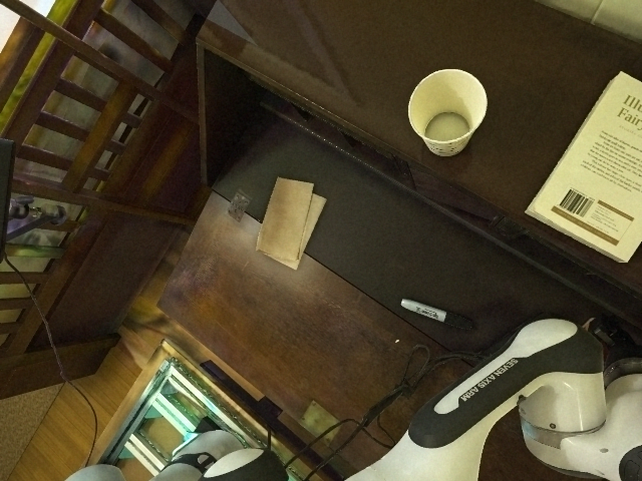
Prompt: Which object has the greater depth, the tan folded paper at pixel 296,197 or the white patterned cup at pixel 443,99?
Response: the tan folded paper

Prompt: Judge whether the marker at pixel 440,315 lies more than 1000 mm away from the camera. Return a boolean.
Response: false

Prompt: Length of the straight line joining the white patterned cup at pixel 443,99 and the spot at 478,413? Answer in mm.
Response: 386 mm

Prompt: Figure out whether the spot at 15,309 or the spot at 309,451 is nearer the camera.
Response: the spot at 309,451

